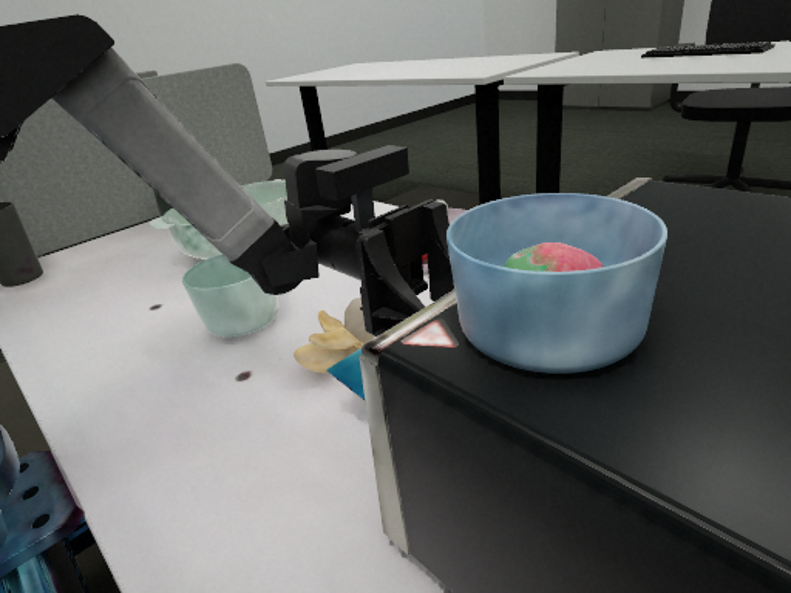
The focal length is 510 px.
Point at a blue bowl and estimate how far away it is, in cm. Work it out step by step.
Pixel: (550, 338)
Edges: (454, 283), (656, 283)
Apparent size = 656 - 454 = 202 px
Actual size: about 9.8 cm
Depth = focal length * actual size / apparent size = 510 * 9.8 / 202 = 24.7 cm
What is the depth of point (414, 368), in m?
0.28
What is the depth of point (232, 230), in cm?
45.3
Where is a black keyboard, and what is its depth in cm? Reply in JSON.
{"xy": [745, 47], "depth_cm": 155.5}
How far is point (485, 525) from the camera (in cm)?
28.6
